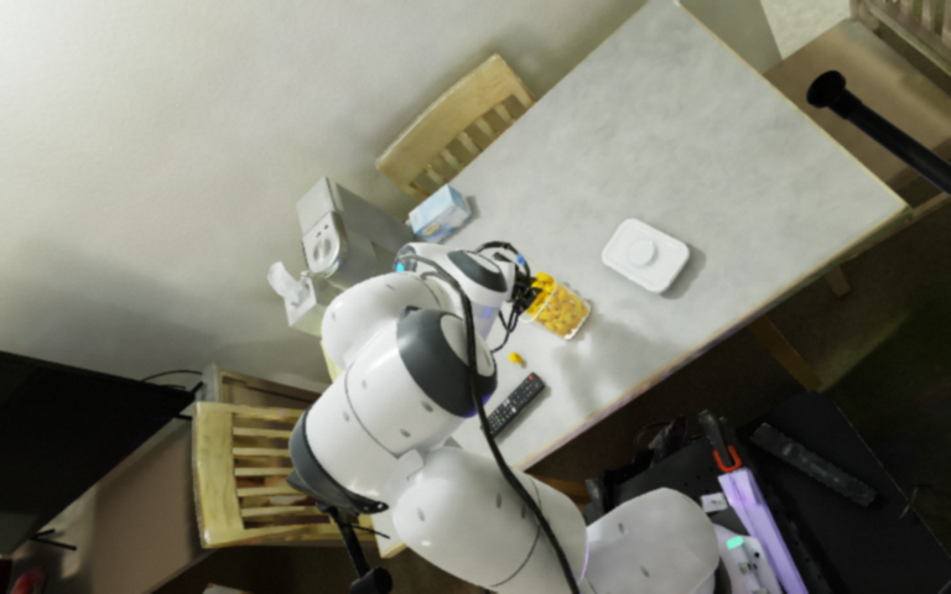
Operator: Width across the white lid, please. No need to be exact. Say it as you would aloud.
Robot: Ten centimetres.
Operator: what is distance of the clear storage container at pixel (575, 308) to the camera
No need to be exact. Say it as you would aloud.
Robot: One hundred nineteen centimetres.
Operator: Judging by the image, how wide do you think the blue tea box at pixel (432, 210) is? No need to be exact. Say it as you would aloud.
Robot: Ten centimetres.
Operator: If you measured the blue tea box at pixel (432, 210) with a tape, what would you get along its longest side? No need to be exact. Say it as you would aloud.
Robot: Fifteen centimetres.
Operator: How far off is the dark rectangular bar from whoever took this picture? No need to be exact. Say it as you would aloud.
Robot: Ninety-five centimetres.
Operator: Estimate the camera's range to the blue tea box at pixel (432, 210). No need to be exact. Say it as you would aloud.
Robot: One hundred fifty centimetres.
